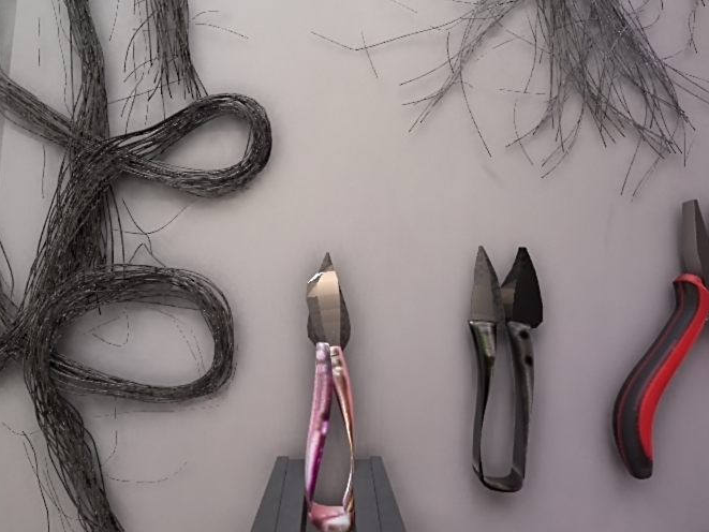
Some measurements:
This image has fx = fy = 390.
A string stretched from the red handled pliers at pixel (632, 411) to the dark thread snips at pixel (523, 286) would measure 6.4cm.
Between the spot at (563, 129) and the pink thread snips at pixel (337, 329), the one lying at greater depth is the spot at (563, 129).
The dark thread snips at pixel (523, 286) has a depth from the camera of 17.3cm.
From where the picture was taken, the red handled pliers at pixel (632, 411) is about 16.3cm away.
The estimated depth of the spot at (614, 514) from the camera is 17.1cm.
